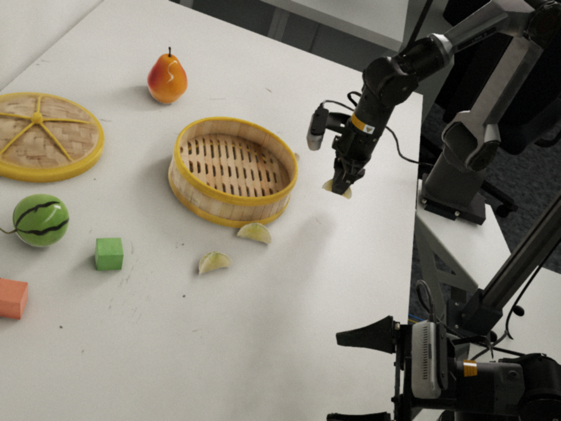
Does the orange pear at pixel (162, 80) surpass 10 centimeters in width? Reply YES or NO. -> NO
Edge to edge, how wide is the bamboo steamer at pixel (246, 135)? Answer in a sentence. -> The estimated width of the bamboo steamer at pixel (246, 135) is 20.6 centimeters.
Between the bamboo steamer at pixel (246, 135) and the green cube at pixel (107, 256), which is nearer the lens? Answer in a sentence. -> The green cube at pixel (107, 256) and the bamboo steamer at pixel (246, 135) differ in depth, and the closer of them is the green cube.
